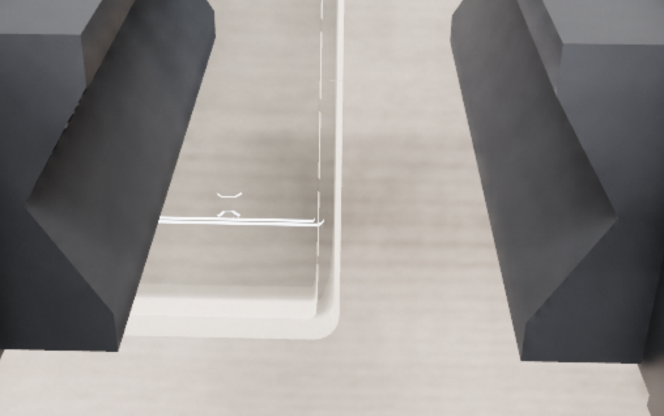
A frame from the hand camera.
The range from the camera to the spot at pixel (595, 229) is 62 mm.
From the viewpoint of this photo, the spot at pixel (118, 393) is 147 mm away.
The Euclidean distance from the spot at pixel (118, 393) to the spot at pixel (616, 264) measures 100 mm.
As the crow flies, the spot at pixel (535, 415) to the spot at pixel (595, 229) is 90 mm.
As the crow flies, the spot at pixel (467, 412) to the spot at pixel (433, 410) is 5 mm.
